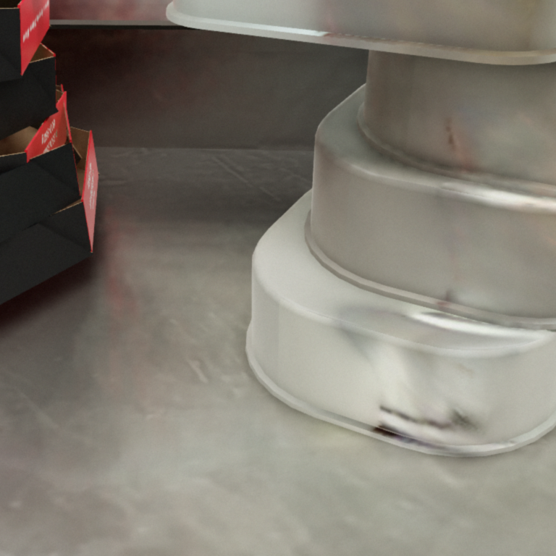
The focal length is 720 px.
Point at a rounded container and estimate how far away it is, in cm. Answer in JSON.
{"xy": [344, 368], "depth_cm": 37.6}
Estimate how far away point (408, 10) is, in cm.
29.1
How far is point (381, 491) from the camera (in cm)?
35.6
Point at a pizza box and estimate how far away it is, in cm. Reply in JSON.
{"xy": [54, 185], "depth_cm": 45.4}
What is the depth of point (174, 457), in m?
0.376
